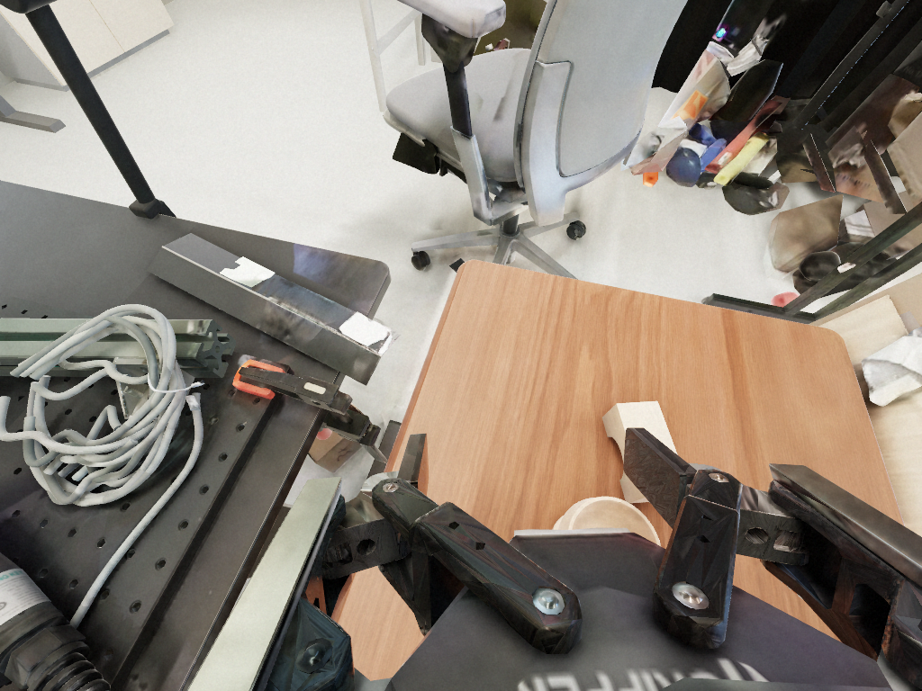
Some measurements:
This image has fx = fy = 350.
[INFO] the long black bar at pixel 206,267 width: 2.5 inches
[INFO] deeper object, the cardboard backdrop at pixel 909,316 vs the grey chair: the grey chair
